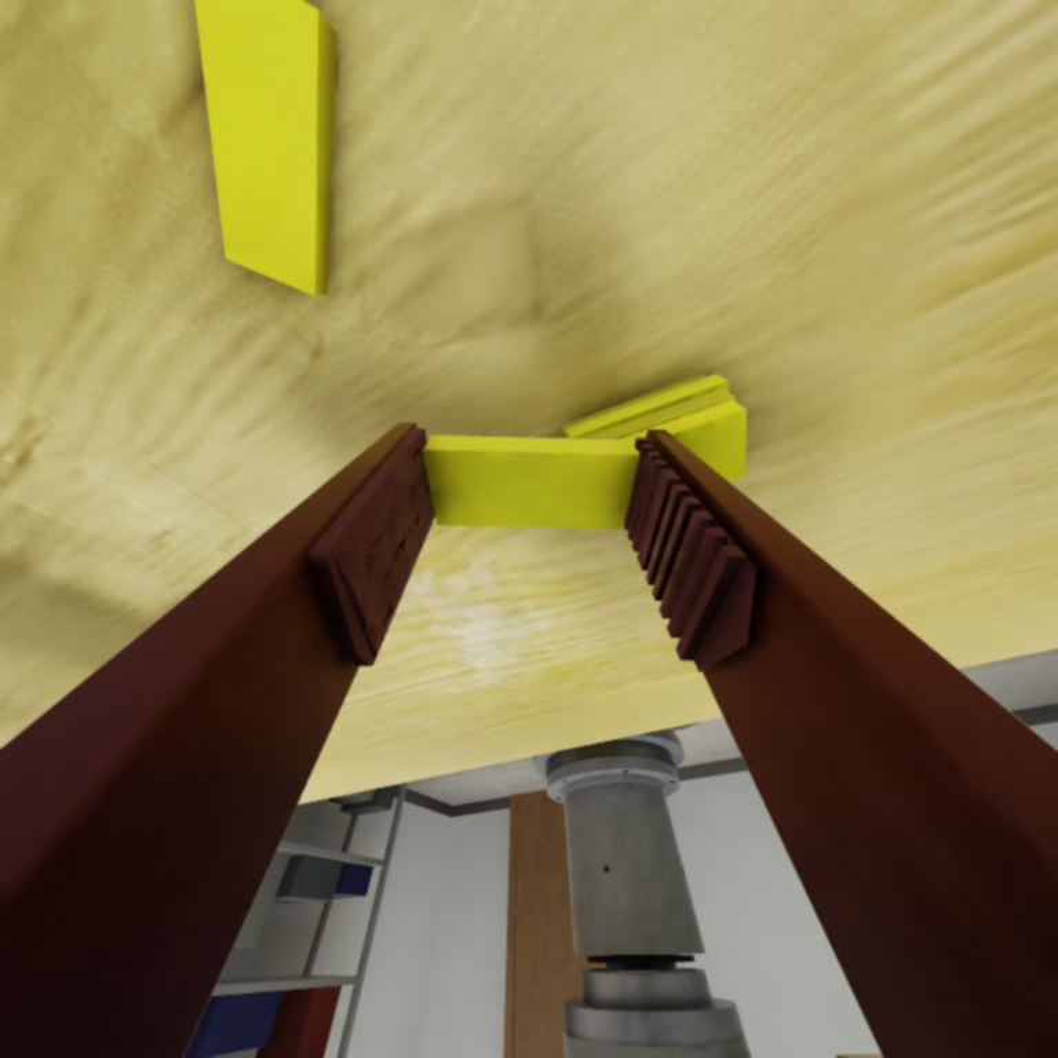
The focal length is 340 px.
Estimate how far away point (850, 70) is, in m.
0.069
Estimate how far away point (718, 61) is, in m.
0.068
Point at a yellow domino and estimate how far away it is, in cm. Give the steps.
Position in the image: (548, 496)
Edges: (428, 480), (632, 484)
Size in the image = √((632 − 428)² + (484 − 480)²) = 204 px
True size ≈ 4.5 cm
Depth = focal length × true size / size in the image = 340 × 4.5 / 204 = 7.5 cm
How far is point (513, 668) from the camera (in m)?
0.213
